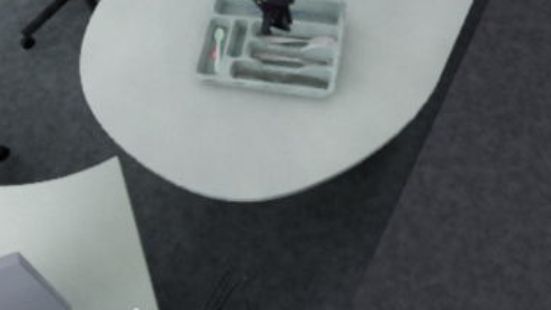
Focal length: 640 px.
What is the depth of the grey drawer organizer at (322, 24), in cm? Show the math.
Actual size ≈ 36.2 cm
Edge pixels: (204, 31), (340, 50)
Apparent size = sqrt((340 - 204)^2 + (50 - 31)^2) = 137 px
Depth = focal length * actual size / apparent size = 640 * 36.2 / 137 = 169.1 cm
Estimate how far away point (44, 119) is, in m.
2.437
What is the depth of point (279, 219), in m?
2.212
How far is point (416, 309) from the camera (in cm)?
205.0
